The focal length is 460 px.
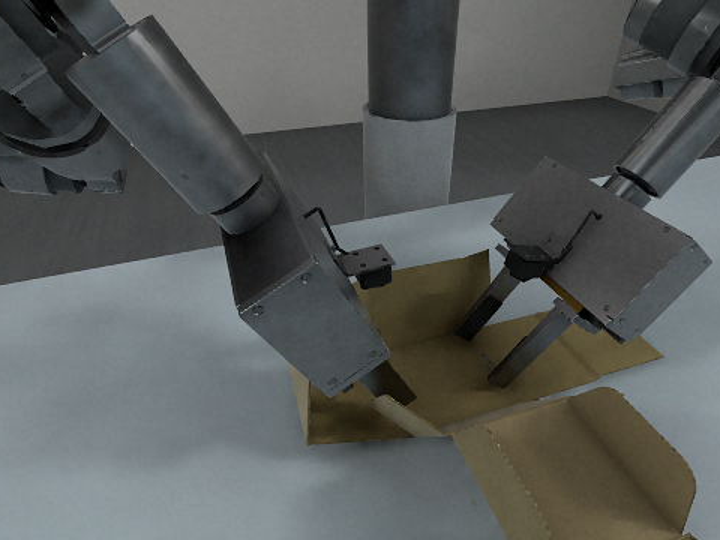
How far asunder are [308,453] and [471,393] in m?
0.148

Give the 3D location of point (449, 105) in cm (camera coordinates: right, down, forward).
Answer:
(14.5, -26.6, 73.5)

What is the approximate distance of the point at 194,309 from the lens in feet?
1.690

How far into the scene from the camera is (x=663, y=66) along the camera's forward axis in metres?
0.568

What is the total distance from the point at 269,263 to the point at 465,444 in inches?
6.29

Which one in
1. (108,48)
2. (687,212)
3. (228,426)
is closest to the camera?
(108,48)

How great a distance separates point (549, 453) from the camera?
278 millimetres

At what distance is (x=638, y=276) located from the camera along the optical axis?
1.030 ft

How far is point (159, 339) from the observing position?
47.7 cm

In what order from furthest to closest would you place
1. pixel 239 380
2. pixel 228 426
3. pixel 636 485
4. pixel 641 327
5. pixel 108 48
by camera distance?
pixel 239 380 > pixel 228 426 > pixel 641 327 > pixel 636 485 > pixel 108 48

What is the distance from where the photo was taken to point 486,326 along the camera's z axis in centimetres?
47.2

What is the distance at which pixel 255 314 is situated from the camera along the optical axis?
0.216 meters

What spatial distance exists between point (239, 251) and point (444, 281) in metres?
0.246

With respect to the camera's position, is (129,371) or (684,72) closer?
(684,72)

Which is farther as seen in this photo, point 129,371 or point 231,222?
point 129,371

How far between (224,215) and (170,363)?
0.249 meters

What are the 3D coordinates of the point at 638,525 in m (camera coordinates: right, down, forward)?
(0.152, 0.139, 0.239)

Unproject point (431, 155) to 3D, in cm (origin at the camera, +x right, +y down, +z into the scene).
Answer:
(11.7, -18.7, 74.0)

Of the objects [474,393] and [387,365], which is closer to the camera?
[387,365]

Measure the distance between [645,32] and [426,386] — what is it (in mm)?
346

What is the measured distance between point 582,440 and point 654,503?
0.049 metres

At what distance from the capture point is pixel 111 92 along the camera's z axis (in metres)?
0.205

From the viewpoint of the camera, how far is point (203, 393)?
0.416 m
